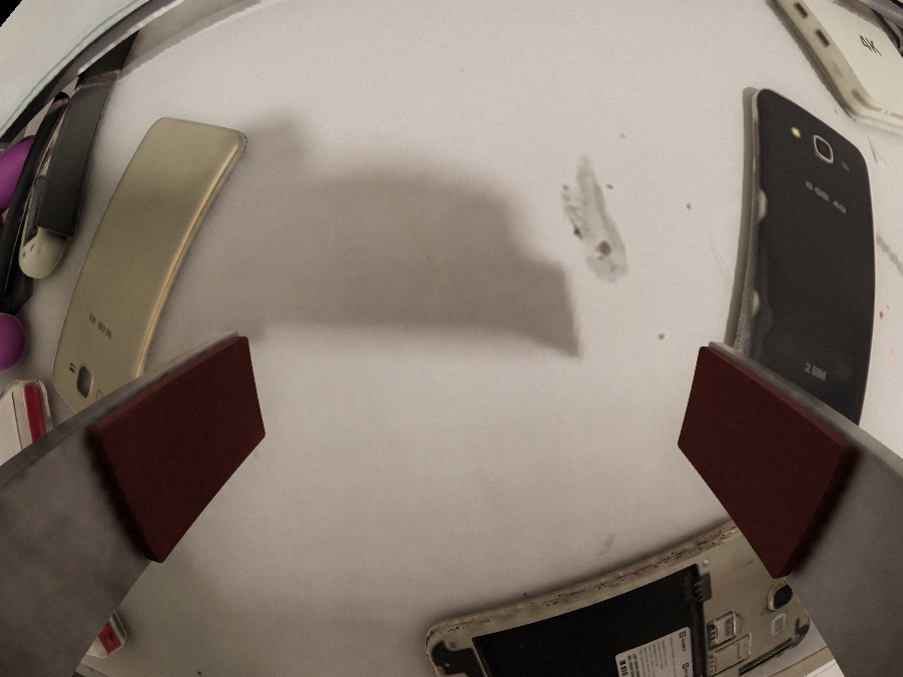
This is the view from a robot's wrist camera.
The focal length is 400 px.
### In which lateral direction, left or right, does the black phone near x=806, y=231 sit relative to the gripper?
Options: left | right
right

### Relative to the hand, does the gold phone back cover near x=119, y=346 fall on the left or right?
Options: left | right
left

### The surface at x=752, y=329 vs. the surface at x=807, y=340 — which is nearer the gripper?
Options: the surface at x=807, y=340 | the surface at x=752, y=329
the surface at x=752, y=329

### Going by the picture from the wrist, should the gripper shift up or shift down to point at the black phone near x=806, y=231?
Options: down | up
up

### How far is the gold phone back cover near x=119, y=346 beyond where the jaws currently end, along the gripper axis?
Options: 108 mm | 235 mm | 50 mm | 512 mm
50 mm

### So is the surface at x=547, y=621 left of the fingers, or right of them?
Options: right | left
right

### Is the black phone near x=806, y=231 beyond where the jaws end up after a 90 mm advance along their pointing direction?
Options: Yes | No
No

### Robot, how far forward along the approach axis is the surface at x=547, y=621 from your fingertips in mm?
8 mm

